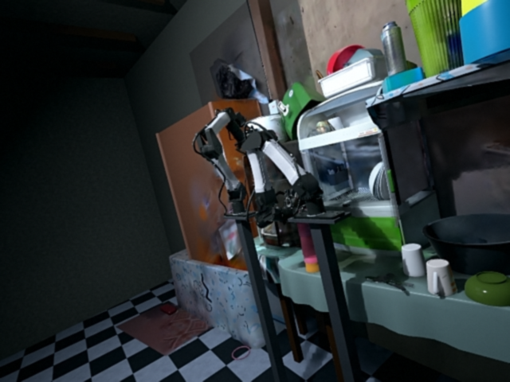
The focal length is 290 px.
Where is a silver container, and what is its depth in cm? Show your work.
Position in the image: (397, 57)
Edges: (389, 25), (398, 73)
Span in the image = sqrt((398 - 389)^2 + (73 - 25)^2) = 49 px
True span ≈ 17.0 cm
Distance from the camera = focal length * true span / span in the image = 290 * 17.0 / 49 = 100.6 cm
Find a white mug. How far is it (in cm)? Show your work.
Position in the image: (417, 261)
Edges: (412, 243), (415, 276)
Span in the image = sqrt((415 - 412)^2 + (276 - 243)^2) = 33 px
True span ≈ 12.1 cm
Distance from the camera = focal length * true span / span in the image = 290 * 12.1 / 33 = 106.3 cm
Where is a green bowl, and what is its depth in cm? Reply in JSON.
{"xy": [481, 286], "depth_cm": 82.3}
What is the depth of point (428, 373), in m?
1.609
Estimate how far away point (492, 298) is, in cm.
79.4
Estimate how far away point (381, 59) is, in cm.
130.0
